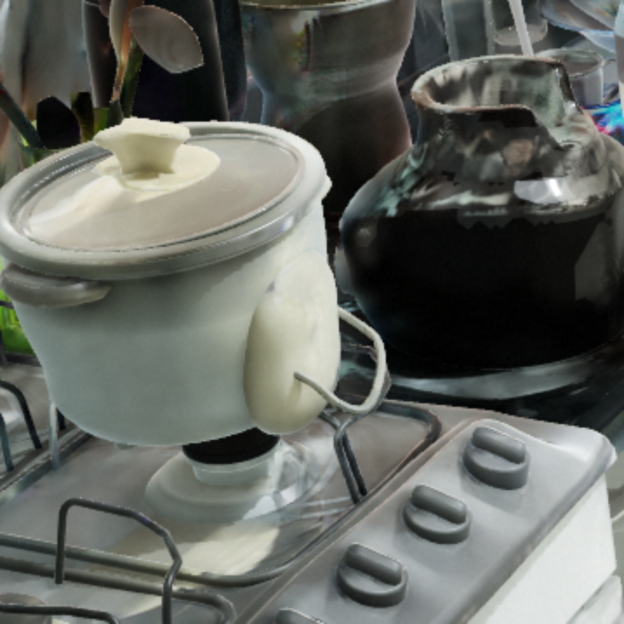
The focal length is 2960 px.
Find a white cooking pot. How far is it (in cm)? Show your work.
Location: (256, 296)
Edges: (12, 300), (330, 268)
Size in pixels = sqrt((330 - 12)**2 + (300 - 268)**2) = 320 px
True size ~ 19.1 cm
Distance = focal length * true size / size in pixels = 2960 * 19.1 / 320 = 176.7 cm
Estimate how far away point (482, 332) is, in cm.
214.1
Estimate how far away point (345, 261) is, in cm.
223.4
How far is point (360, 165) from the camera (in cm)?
244.1
